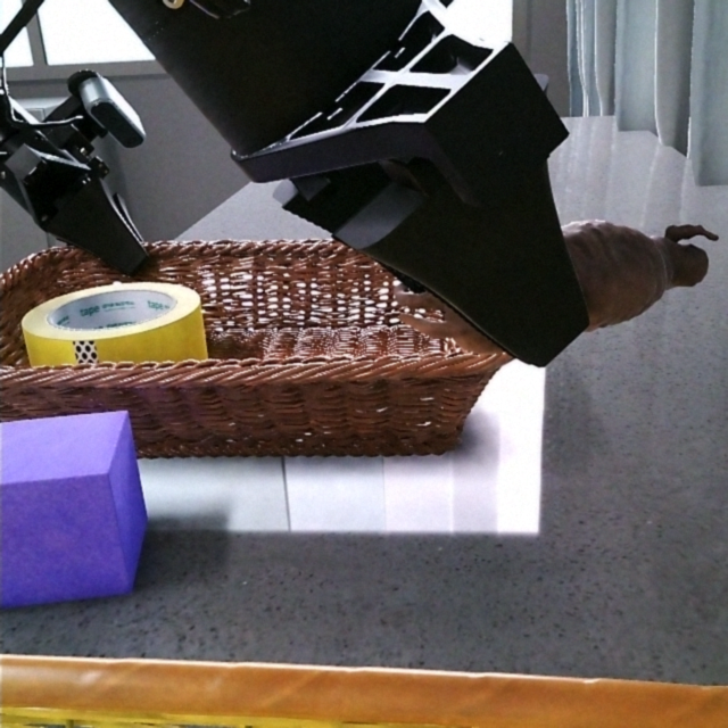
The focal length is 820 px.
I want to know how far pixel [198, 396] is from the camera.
roughly 16.6 in
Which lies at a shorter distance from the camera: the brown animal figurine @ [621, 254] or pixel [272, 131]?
pixel [272, 131]
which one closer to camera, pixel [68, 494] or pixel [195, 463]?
pixel [68, 494]
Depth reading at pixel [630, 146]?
roughly 54.6 in
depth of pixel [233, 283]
roughly 24.1 in
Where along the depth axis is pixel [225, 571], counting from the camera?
roughly 14.3 in
